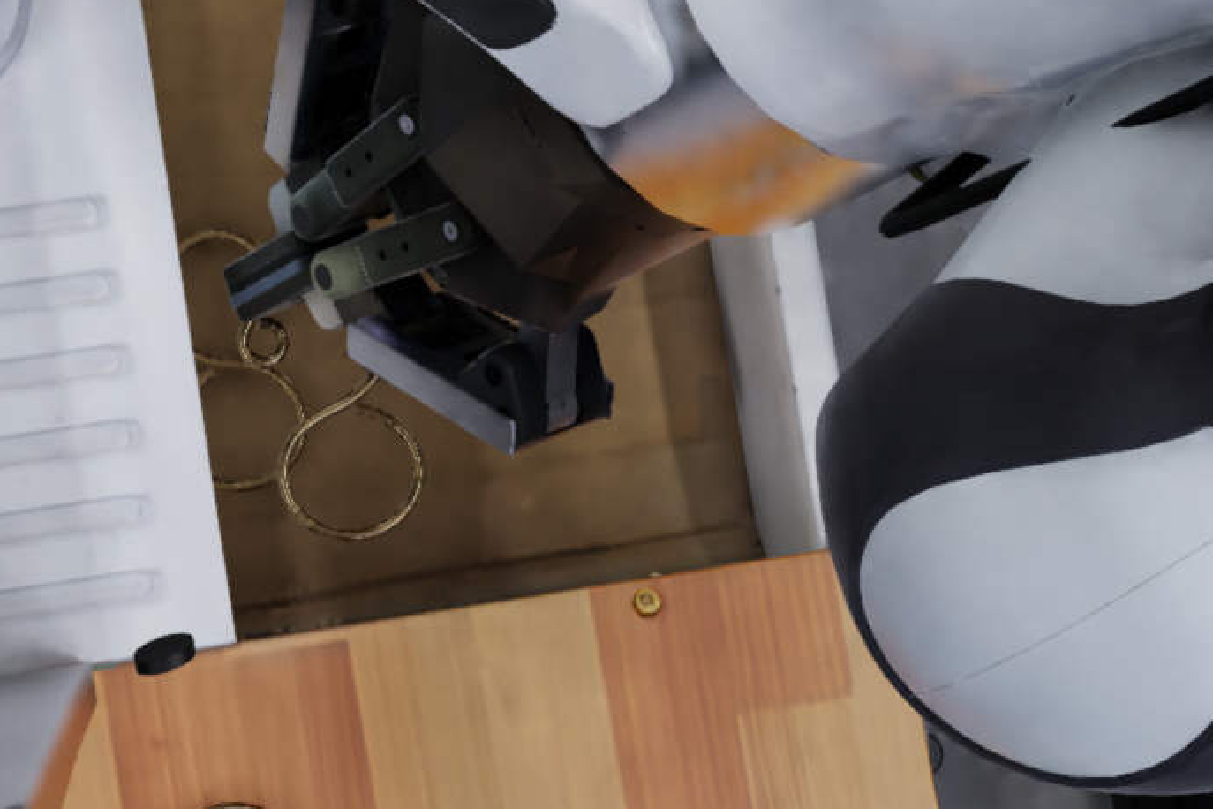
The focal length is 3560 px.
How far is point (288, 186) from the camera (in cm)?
84.4
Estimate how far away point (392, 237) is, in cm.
80.2
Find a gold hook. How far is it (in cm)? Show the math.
Pixel: (401, 426)
Edges: (291, 513), (410, 431)
Apparent span = sqrt((410 - 291)^2 + (513 - 431)^2) = 145 px
Actual span ≈ 3.6 cm
Depth = focal length * actual span / apparent span = 3560 * 3.6 / 145 = 88.4 cm
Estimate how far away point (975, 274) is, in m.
0.606
